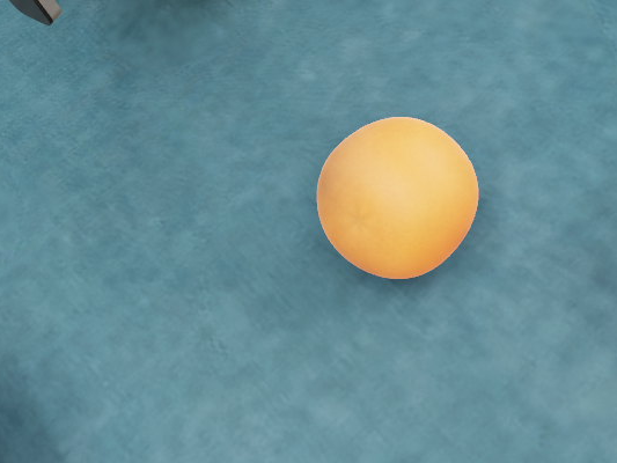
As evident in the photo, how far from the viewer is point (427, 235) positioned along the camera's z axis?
1.019 ft

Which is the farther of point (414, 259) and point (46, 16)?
point (414, 259)

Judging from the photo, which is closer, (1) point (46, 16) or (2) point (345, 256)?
(1) point (46, 16)

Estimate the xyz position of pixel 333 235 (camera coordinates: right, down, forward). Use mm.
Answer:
(12, 2, 330)

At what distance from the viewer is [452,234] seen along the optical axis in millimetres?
317

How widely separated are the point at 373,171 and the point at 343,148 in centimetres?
2.6

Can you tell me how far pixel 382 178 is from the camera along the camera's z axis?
1.008 ft

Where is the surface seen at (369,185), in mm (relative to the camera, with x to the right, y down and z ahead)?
(27, -20, 309)

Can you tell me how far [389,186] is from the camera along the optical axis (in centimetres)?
30.6

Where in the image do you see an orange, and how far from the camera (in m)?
(375, 221), 0.311 m

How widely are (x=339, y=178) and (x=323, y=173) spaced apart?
0.017 metres

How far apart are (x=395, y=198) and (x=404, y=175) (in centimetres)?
1.1

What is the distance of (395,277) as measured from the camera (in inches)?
13.11

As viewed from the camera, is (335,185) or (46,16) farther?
(335,185)

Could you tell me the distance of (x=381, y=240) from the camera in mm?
313

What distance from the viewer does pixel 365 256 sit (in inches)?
12.71

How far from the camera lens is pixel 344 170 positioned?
31.9 centimetres
